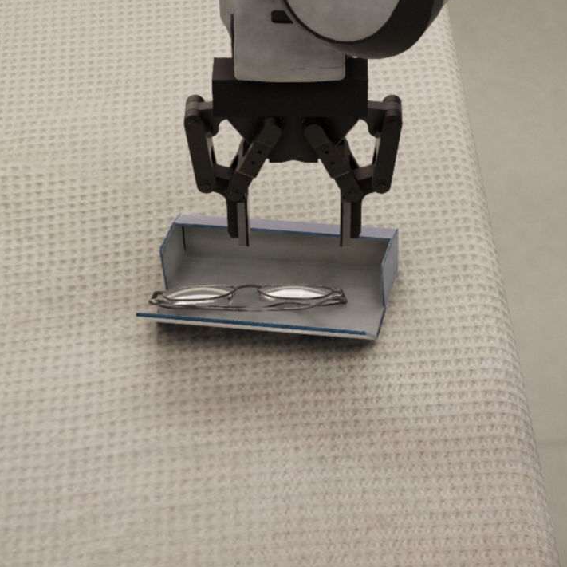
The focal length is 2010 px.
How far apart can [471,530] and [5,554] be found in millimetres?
274

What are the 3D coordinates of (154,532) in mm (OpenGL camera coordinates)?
(-77, -147, -1193)

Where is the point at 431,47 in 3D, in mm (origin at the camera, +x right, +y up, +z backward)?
(124, 198, -1687)

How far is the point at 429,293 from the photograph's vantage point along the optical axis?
1.385 meters

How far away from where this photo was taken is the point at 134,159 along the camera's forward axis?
155.7 centimetres

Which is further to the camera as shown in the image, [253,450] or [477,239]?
[477,239]

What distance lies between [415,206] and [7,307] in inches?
12.16

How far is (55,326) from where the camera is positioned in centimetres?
137.5

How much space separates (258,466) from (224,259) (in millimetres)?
230

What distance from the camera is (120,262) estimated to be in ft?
4.715

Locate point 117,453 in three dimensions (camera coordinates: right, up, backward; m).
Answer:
(-0.104, -0.106, -1.257)

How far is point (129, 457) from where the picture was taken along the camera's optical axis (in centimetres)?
125.3

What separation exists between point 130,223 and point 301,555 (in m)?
0.390

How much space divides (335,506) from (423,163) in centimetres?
40.4

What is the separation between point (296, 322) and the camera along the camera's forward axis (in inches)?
53.49

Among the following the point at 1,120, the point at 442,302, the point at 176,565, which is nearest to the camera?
the point at 176,565

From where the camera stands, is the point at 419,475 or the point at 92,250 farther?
the point at 92,250

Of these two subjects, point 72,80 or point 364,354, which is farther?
point 72,80

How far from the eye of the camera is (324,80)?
3.772 feet

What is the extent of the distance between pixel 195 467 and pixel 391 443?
0.402ft

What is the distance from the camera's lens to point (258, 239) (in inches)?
55.90

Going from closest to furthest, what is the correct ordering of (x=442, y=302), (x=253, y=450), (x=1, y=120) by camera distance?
(x=253, y=450), (x=442, y=302), (x=1, y=120)

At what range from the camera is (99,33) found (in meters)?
1.738
